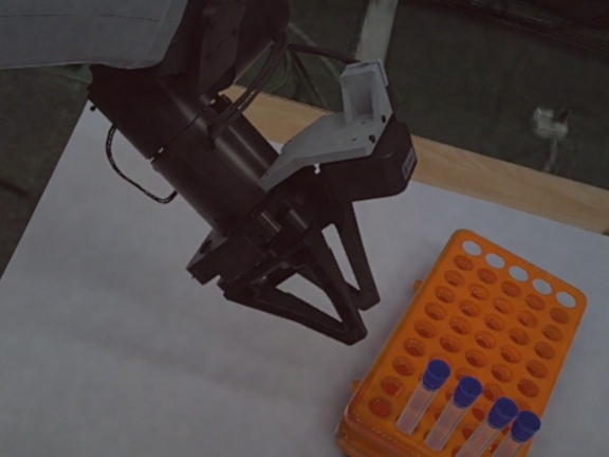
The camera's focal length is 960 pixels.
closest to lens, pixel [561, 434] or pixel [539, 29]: Pixel [561, 434]
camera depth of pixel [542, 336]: 77 cm
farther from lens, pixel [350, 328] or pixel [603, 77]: Pixel [603, 77]
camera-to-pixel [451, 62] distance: 222 cm
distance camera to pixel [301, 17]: 219 cm
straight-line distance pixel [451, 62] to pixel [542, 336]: 153 cm
